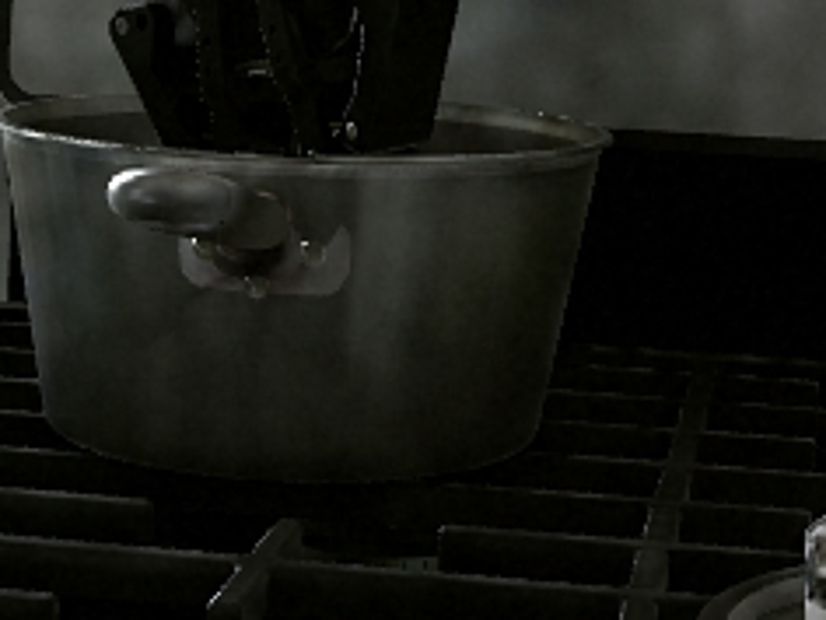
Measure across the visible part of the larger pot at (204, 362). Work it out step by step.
Real size ~ 16.5 cm
Edges: (25, 284), (566, 296)
Size in the image = sqrt((566 - 25)**2 + (296 - 284)**2) = 541 px
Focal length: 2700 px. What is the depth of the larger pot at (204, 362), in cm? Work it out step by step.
Depth = focal length * real size / size in the image = 2700 * 16.5 / 541 = 82.3 cm
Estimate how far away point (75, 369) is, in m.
0.821
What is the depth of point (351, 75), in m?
0.808
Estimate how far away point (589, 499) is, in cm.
80.0
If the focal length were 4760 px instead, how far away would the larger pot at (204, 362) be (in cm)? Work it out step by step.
Depth = focal length * real size / size in the image = 4760 * 16.5 / 541 = 145.2 cm
